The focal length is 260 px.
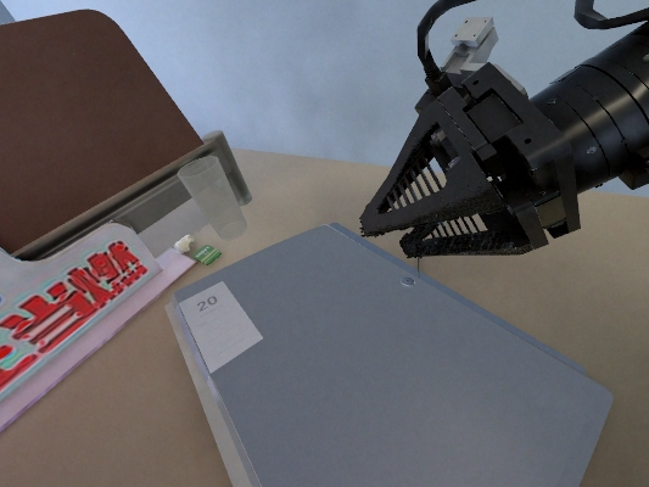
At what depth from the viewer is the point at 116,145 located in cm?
33.6

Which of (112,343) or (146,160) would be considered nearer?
(112,343)

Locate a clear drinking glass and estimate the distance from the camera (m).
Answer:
(231,220), 0.422 m

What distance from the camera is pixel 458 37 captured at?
7.00 inches

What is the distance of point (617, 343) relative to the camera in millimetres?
236

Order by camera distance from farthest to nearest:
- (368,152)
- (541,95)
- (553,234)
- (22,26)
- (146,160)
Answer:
1. (368,152)
2. (146,160)
3. (22,26)
4. (553,234)
5. (541,95)

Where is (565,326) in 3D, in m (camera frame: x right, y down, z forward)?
(0.218, 0.076, 0.253)

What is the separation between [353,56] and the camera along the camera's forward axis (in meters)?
1.449

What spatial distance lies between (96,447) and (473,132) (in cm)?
40.1

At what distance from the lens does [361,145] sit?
1794 millimetres

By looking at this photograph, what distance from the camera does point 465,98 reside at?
182mm

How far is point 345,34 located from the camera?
4.594 feet

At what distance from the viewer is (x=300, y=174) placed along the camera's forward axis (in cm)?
57.1

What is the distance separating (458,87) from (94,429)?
450mm

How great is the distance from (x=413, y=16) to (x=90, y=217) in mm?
1492

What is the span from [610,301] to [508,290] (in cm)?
8.0

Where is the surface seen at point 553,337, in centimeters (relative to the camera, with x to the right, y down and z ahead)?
(20.3, 8.4, 24.8)

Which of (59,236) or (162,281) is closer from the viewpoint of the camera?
(59,236)
